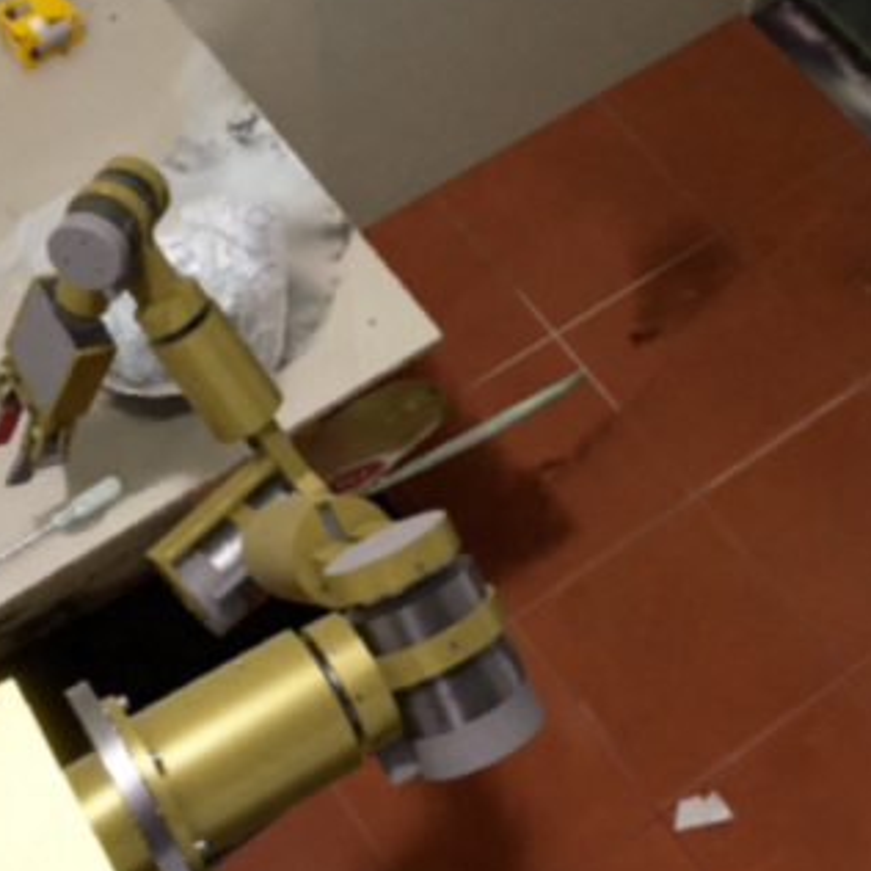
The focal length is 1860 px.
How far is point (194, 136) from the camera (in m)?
2.039
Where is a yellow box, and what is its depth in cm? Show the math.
Position in the image: (37, 31)
Edge pixels: (2, 42), (71, 8)
Apparent size = sqrt((71 - 2)^2 + (42 - 8)^2) = 77 px
Physical size: about 8.9 cm
Depth = focal length * physical size / apparent size = 1860 * 8.9 / 77 = 215.0 cm
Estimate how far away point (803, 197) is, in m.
2.993
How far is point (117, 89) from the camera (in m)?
2.071
